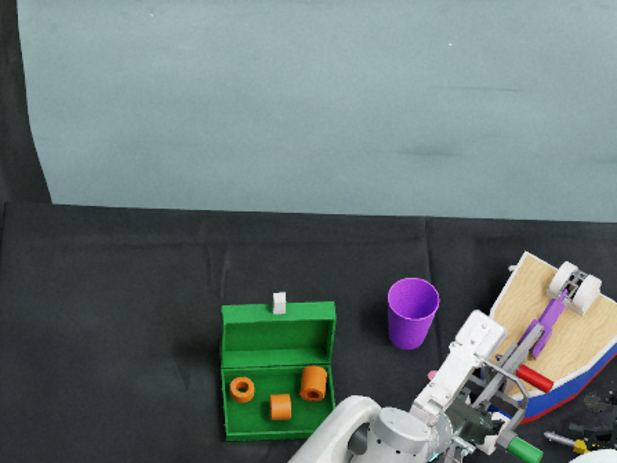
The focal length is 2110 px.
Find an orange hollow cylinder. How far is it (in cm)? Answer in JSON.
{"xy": [311, 389], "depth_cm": 258.0}
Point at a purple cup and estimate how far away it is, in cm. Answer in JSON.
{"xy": [403, 315], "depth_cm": 266.7}
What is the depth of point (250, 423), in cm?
258.5
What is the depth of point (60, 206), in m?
2.772
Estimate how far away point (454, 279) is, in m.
2.715
